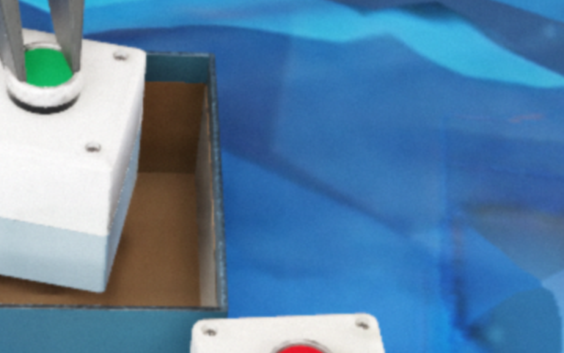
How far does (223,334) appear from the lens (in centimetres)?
91.5

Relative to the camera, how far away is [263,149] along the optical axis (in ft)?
3.63

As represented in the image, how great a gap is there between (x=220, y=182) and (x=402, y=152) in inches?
6.10

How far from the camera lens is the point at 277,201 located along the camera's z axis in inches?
42.63

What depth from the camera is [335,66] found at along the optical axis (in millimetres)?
1144

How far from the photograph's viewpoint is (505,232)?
1.08 m

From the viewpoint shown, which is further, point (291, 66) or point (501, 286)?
point (291, 66)

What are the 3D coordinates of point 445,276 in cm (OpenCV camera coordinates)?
(7.2, 4.4, 106.1)

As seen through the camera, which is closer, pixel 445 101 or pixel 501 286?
pixel 501 286

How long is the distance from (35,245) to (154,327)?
0.200 ft

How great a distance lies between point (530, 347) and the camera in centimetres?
103.7

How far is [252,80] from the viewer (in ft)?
3.71

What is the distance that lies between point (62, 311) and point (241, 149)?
200 mm

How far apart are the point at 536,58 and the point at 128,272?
0.821 feet

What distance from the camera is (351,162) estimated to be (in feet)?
3.62

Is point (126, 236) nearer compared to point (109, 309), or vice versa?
point (109, 309)

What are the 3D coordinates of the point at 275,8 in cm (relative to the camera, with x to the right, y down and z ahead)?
(-0.3, -8.1, 116.4)
